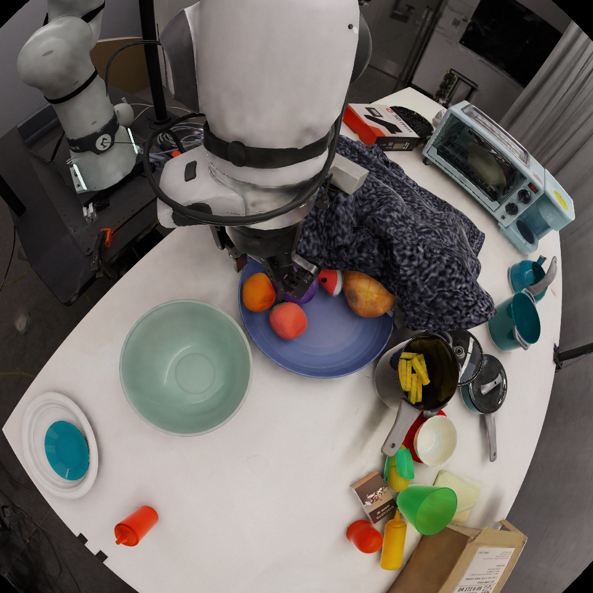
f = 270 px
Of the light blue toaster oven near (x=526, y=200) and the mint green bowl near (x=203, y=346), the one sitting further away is the light blue toaster oven.
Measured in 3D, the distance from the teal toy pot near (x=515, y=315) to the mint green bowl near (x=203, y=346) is 65.3 centimetres.
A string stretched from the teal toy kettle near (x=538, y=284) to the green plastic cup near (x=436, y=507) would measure 52.6 centimetres.
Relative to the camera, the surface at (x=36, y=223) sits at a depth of 45.7 centimetres.
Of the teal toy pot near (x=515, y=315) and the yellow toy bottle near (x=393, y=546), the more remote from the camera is the teal toy pot.
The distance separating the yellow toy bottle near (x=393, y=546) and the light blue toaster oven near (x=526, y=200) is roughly 79.5 centimetres.
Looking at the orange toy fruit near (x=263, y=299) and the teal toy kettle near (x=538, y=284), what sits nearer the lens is the orange toy fruit.
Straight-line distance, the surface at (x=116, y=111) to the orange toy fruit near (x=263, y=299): 65.8 centimetres.
